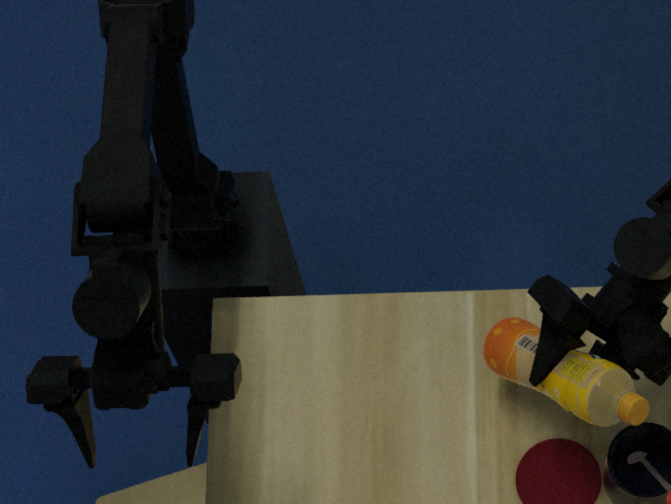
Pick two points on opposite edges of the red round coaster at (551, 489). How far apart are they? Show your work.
True span ~ 9.0 cm
Edges: (515, 479), (601, 479)
Apparent span = 601 - 515 = 86 px
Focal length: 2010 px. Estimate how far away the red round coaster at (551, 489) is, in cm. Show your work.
Distance from the camera = focal length * true span / apparent span = 2010 * 9.0 / 86 = 210.3 cm
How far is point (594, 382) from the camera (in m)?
1.980
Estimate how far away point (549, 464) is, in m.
2.136
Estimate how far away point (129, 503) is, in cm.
240.9
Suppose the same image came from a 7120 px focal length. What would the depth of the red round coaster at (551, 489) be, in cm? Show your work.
Distance from the camera = focal length * true span / apparent span = 7120 * 9.0 / 86 = 745.1 cm
